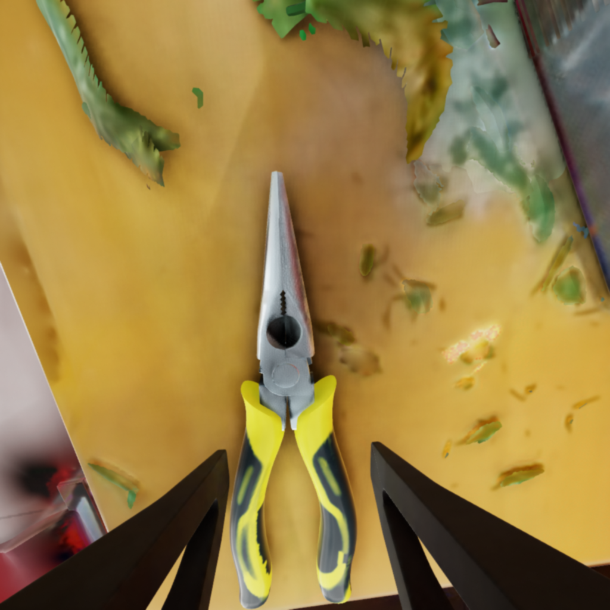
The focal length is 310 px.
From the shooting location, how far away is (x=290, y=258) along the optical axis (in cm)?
9.0

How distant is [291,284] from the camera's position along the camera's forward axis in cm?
9.1

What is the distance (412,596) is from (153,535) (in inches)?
2.53

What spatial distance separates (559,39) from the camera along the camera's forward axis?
0.259ft

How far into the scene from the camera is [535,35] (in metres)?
0.08

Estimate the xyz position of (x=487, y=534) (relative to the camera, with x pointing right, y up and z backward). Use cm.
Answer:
(3.2, -4.0, -5.3)

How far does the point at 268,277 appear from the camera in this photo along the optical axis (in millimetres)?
91

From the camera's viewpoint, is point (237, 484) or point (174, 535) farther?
point (237, 484)

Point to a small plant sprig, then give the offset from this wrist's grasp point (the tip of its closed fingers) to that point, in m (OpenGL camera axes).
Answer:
(423, 48), offset (0.027, 0.109, 0.041)

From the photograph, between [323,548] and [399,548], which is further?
[323,548]

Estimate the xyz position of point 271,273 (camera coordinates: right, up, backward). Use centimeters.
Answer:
(-1.0, 0.9, -9.1)

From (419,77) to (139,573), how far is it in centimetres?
10.8

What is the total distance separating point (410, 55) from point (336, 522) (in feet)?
0.47

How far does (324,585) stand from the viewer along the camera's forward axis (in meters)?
0.12

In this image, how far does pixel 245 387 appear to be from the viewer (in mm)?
104

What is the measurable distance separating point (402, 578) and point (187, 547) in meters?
0.06

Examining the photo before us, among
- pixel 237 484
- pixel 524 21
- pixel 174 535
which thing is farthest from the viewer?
pixel 237 484

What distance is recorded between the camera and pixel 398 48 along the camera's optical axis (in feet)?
0.22
